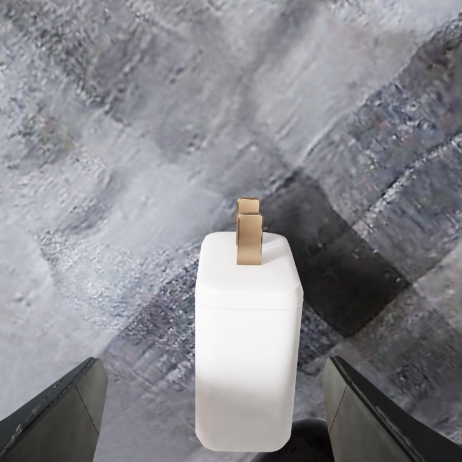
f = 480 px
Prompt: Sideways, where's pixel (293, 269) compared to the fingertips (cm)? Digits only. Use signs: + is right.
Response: 2.0

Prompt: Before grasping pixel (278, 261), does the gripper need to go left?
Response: no

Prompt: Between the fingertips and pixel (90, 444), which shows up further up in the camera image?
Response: the fingertips

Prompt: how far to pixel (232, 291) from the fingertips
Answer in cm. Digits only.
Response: 1.8

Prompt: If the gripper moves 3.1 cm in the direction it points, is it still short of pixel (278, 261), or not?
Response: no

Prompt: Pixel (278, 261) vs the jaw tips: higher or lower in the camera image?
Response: higher

